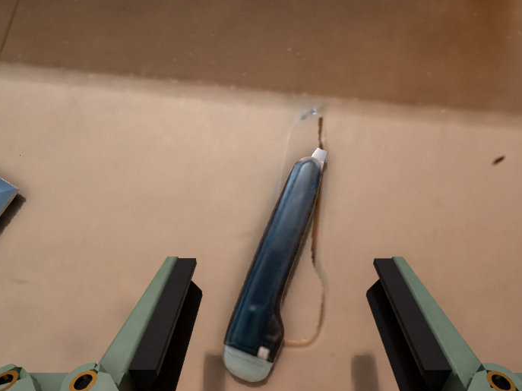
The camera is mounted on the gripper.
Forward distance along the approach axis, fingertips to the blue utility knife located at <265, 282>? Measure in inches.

Close to 0.9 inches.

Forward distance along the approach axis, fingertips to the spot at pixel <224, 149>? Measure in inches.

Close to 3.7 inches.

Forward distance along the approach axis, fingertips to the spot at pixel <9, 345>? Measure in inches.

Close to 0.3 inches.

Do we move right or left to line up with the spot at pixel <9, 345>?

For the spot at pixel <9, 345>, it's left.

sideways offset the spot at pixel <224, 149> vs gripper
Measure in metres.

0.039 metres to the left to line up with the spot at pixel <224, 149>.

